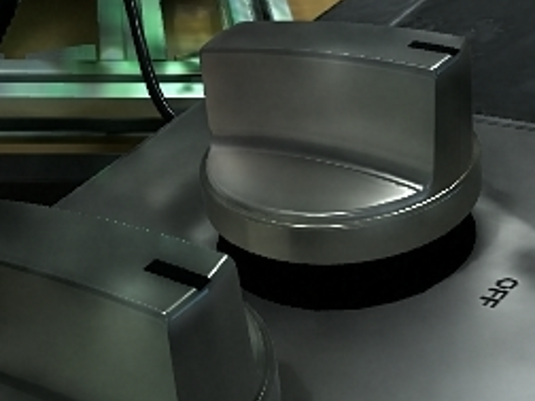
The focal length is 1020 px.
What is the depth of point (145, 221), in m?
0.22
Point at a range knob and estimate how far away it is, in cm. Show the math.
Pixel: (319, 113)
Opposite edges: (210, 143), (479, 143)
Apparent span = 479 - 210 = 269 px
True span ~ 5.1 cm
Distance = focal length * true span / apparent span = 1020 * 5.1 / 269 = 19.3 cm
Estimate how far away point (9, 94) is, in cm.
50.8
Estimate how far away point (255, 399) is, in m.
0.14
